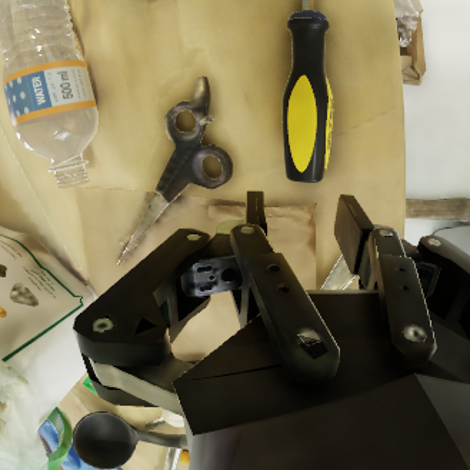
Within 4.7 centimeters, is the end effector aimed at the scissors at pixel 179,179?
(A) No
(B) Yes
A
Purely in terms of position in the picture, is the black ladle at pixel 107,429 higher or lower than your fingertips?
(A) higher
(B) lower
B
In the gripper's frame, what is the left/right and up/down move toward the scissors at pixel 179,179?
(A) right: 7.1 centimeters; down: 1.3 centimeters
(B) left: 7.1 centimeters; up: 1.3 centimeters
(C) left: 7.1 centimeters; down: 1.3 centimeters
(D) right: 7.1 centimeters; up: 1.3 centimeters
C
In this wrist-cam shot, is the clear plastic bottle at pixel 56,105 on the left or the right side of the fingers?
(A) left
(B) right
A
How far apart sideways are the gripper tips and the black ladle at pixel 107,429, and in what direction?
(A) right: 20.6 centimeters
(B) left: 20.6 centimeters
B
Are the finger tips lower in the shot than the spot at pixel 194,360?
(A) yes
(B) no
B
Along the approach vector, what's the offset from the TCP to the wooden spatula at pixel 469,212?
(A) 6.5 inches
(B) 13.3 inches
A
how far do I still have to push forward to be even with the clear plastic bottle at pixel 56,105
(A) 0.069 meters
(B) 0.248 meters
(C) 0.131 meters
A
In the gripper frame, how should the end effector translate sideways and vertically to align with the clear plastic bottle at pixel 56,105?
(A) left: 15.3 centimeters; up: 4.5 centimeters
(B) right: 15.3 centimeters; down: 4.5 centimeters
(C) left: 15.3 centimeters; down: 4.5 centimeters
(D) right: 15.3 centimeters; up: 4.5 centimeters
A
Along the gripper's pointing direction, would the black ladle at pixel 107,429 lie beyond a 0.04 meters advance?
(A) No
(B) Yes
B
